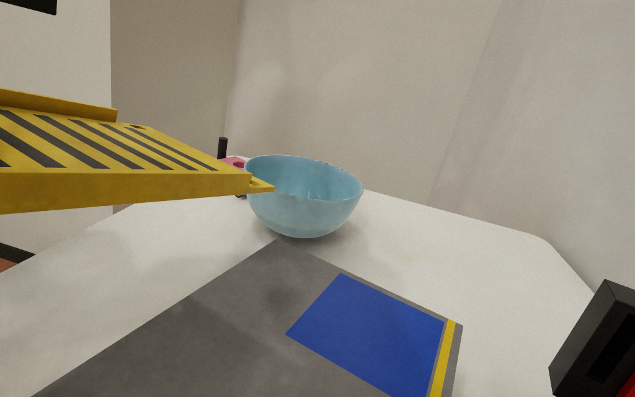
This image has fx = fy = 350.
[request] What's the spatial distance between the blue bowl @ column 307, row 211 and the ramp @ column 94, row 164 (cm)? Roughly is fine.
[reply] 27 cm
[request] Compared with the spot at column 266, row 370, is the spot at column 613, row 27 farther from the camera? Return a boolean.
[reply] true
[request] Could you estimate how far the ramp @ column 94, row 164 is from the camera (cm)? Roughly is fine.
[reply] 12 cm
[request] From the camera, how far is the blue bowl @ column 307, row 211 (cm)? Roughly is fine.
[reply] 37 cm
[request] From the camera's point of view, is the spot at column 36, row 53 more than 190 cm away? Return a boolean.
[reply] false
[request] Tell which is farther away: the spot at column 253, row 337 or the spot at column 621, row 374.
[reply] the spot at column 253, row 337
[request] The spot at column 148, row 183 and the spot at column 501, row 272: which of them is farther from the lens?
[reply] the spot at column 501, row 272
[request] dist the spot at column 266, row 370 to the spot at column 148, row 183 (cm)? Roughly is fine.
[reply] 14 cm
